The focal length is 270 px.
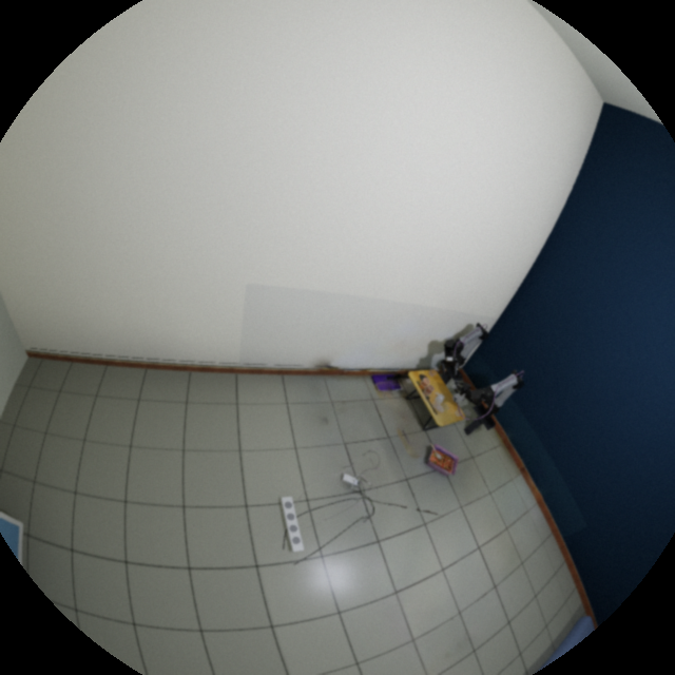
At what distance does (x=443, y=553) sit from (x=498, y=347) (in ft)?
5.28

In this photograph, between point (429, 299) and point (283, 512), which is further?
point (429, 299)

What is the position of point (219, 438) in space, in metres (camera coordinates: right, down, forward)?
(-0.623, 0.533, 1.261)

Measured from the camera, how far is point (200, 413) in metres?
1.32

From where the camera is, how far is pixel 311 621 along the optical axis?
67.9 cm

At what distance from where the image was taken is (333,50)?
59.3cm

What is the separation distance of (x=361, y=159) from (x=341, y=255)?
18.62 inches

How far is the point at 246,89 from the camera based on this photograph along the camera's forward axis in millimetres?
644

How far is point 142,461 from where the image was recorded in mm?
991

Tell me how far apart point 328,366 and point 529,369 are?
1529 mm

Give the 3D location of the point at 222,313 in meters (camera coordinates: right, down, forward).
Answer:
(-0.601, -0.123, 1.306)

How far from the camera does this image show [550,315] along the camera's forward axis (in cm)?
151.8

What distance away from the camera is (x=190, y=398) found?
1.37 meters

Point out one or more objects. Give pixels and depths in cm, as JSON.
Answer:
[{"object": "purple plastic container", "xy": [436, 463], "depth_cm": 147.9}]

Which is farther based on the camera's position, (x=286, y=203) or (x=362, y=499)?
(x=362, y=499)

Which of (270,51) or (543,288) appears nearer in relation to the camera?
(270,51)

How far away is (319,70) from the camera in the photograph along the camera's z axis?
0.65 m

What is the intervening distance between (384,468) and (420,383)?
2.046 ft
